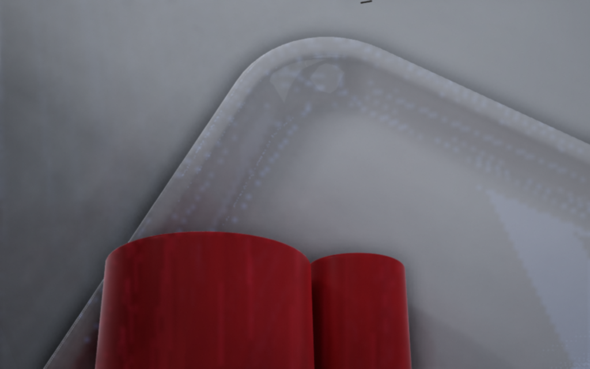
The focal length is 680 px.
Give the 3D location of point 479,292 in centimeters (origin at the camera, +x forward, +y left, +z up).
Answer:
(17.9, -4.8, -2.8)

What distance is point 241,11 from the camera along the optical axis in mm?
215

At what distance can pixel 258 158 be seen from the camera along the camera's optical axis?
0.189 m

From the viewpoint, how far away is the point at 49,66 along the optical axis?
7.92 inches

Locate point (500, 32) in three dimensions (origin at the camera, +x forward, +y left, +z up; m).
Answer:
(0.220, -0.066, 0.049)

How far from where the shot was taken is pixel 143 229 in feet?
0.554

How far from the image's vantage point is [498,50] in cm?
21.7

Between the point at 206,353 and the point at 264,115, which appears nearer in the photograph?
the point at 206,353

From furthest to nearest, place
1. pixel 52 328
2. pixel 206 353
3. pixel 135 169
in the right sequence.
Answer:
pixel 135 169
pixel 52 328
pixel 206 353

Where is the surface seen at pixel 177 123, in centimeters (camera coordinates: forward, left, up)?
(19.6, 3.4, 1.7)

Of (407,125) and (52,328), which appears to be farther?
(407,125)

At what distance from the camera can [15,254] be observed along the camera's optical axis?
0.176m

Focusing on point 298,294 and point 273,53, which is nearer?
point 298,294

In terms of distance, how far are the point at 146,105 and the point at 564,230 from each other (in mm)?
123

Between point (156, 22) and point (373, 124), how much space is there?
0.074 metres

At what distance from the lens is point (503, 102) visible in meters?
0.209

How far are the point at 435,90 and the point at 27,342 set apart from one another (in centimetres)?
12.7

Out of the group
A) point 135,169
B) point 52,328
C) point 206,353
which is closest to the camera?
point 206,353

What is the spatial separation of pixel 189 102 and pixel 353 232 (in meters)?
0.062

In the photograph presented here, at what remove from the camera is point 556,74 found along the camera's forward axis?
0.705 feet

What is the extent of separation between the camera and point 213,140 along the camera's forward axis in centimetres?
18.1

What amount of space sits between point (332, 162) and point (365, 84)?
2.6 cm

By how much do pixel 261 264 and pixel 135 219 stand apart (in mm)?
62
